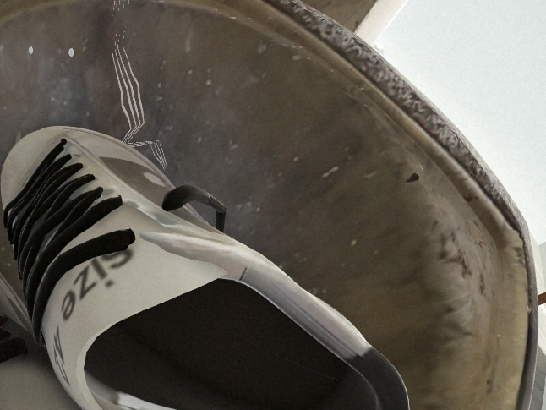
closer: the surface at [300, 127] or the surface at [155, 384]: the surface at [155, 384]
camera range to the surface at [212, 407]: 9.9 centimeters
3D distance between the surface at [208, 46] and the surface at [212, 407]: 23.3 centimeters
the surface at [365, 229] range from camera: 17.2 centimeters
estimated 3D distance, the surface at [337, 243] to the surface at [155, 384]: 14.8 centimeters
range to the surface at [208, 46]: 16.7 centimeters
